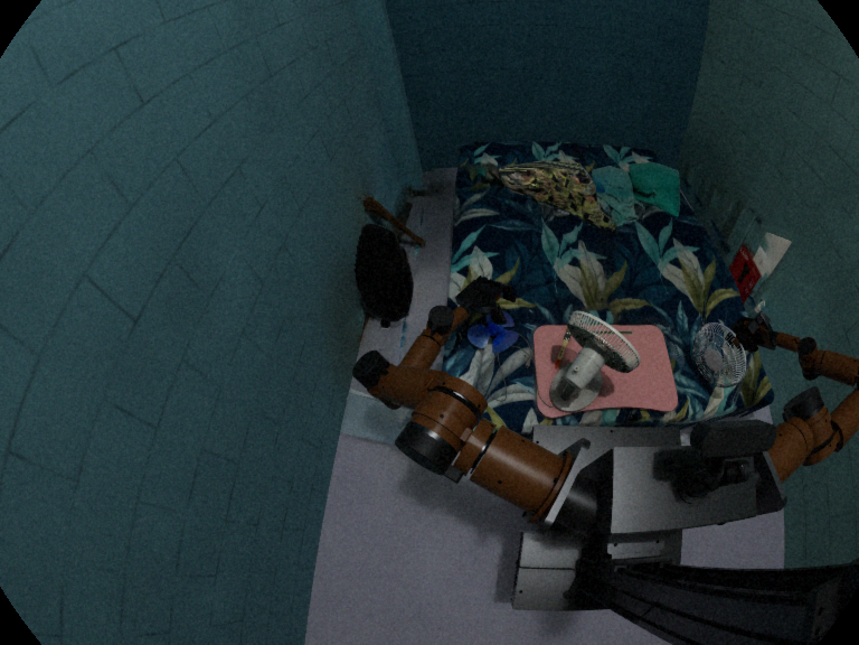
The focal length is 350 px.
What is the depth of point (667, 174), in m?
1.661
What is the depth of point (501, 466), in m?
0.594
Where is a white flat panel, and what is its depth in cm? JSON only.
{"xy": [776, 246], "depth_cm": 112.1}
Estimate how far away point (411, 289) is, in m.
1.803
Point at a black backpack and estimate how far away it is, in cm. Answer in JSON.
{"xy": [389, 273], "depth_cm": 158.9}
